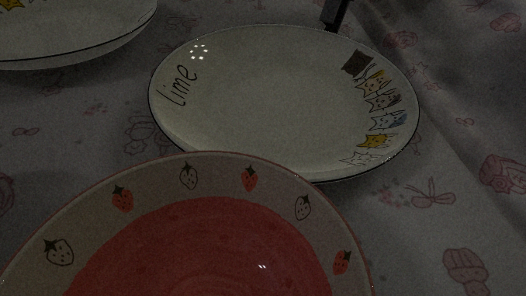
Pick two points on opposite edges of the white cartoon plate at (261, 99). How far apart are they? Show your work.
Physical size: about 20.1 cm
Edge pixels: (156, 66), (415, 131)
Size in the image = sqrt((415 - 156)^2 + (131 - 66)^2) = 267 px
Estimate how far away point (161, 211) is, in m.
0.152
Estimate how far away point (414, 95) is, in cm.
24.2
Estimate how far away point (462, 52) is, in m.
0.303
